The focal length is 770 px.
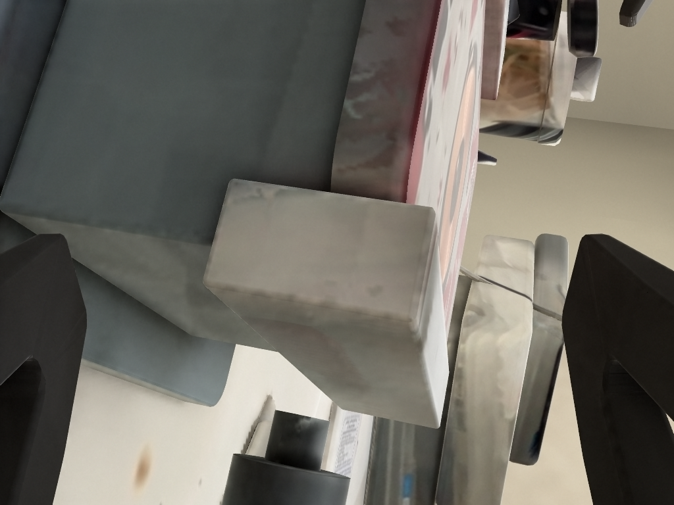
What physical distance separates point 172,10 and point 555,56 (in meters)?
0.444

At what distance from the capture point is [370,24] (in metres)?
0.089

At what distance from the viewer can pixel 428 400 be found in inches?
5.28

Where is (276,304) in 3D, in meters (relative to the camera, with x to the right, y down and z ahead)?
(-0.007, 0.006, 0.085)

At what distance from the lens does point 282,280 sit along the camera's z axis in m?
0.083

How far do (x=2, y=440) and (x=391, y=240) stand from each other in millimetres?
45

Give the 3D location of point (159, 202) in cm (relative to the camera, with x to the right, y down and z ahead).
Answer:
(-2.5, -0.7, 10.7)

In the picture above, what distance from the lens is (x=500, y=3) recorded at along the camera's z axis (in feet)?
0.543

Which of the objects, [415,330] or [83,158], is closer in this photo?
[415,330]

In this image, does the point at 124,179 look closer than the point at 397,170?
No

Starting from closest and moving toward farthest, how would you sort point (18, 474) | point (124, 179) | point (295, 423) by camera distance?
point (18, 474) < point (124, 179) < point (295, 423)

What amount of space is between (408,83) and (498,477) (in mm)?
597

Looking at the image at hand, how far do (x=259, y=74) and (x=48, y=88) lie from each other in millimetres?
33

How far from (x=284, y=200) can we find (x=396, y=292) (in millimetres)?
17

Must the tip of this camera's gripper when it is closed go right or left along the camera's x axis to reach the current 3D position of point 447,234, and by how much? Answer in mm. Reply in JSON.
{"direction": "right", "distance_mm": 25}

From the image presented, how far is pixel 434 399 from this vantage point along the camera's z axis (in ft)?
0.450

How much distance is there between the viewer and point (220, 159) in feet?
0.354

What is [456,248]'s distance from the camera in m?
0.201

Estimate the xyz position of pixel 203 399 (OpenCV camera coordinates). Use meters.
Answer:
(-0.037, 0.040, 0.210)

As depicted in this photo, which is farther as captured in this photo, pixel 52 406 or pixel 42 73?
pixel 42 73

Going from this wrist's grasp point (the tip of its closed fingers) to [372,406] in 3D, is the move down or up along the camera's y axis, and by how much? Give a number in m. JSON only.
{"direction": "down", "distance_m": 0.029}

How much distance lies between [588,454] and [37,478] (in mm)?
60

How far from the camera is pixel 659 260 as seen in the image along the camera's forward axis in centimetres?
165.7

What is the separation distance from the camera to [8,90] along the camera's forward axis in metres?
0.111

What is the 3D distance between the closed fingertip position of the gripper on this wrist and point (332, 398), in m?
0.078

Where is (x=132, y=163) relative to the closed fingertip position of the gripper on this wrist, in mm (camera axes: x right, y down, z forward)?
(-28, -16, 17)

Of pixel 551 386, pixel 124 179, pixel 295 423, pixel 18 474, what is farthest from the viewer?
pixel 551 386
